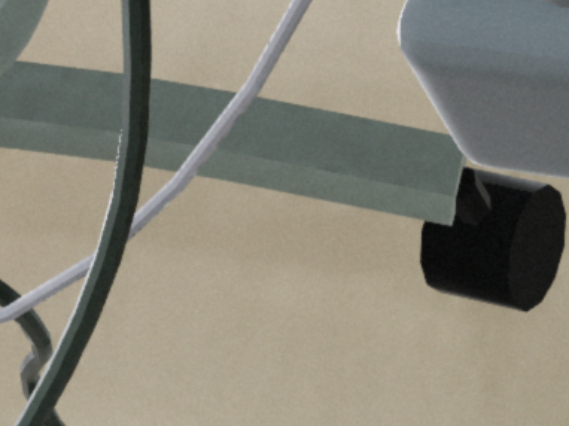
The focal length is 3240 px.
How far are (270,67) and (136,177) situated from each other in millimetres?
29

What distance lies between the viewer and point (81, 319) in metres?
0.502

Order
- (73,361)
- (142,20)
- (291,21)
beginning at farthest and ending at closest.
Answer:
(73,361), (291,21), (142,20)

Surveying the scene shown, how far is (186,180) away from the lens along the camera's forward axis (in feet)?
1.676

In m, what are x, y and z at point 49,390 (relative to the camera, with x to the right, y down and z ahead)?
(-0.037, 0.028, 0.516)

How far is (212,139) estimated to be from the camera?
1.647ft

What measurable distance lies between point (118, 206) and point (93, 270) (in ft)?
0.057

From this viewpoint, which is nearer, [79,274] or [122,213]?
[122,213]

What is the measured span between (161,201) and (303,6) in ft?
0.178

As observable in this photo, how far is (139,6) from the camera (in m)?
0.441

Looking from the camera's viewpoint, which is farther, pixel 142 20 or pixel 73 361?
pixel 73 361

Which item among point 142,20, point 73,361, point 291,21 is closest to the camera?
point 142,20

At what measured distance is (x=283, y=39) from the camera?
1.580ft

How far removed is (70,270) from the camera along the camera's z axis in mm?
533

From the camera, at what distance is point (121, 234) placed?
0.485 m

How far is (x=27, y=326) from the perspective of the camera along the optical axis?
0.604m

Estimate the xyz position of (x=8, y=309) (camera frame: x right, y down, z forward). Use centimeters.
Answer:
(-4.6, 1.6, 54.2)

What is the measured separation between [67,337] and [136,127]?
0.054 meters

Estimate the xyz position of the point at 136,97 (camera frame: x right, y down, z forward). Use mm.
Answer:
(-21, -16, 458)

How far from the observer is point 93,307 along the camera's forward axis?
0.500 metres

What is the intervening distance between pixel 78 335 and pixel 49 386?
0.014 metres

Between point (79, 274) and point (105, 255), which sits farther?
point (79, 274)
